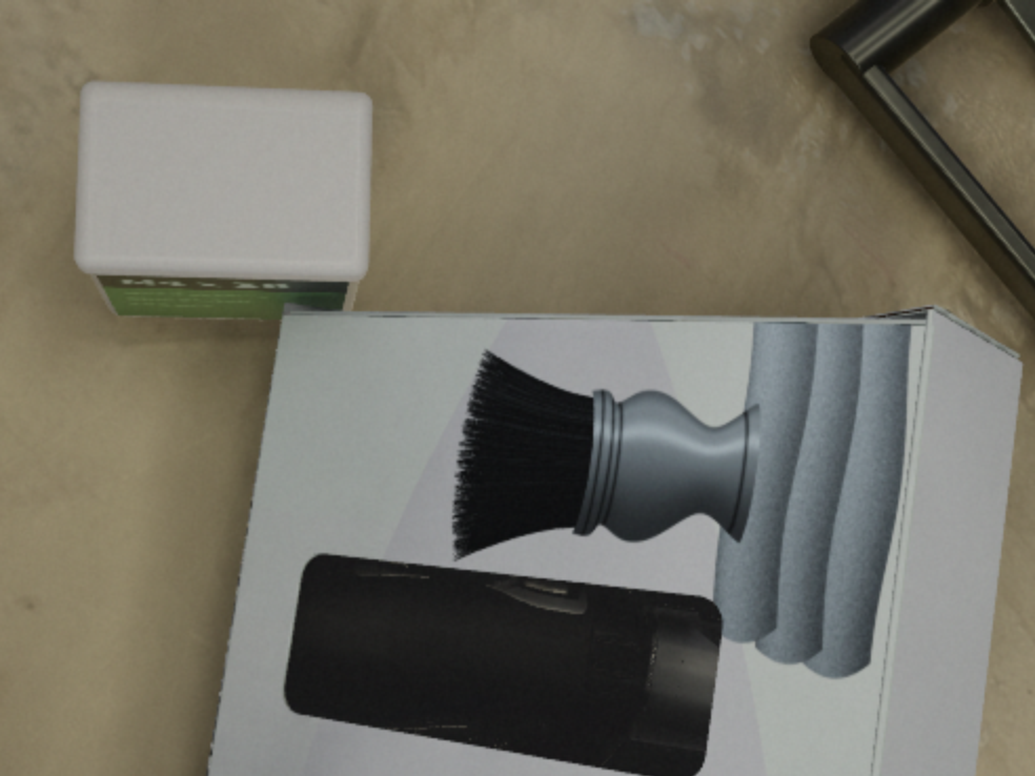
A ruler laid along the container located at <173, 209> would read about 8 centimeters.
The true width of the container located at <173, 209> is 6 centimeters.
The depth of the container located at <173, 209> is 54 centimeters.
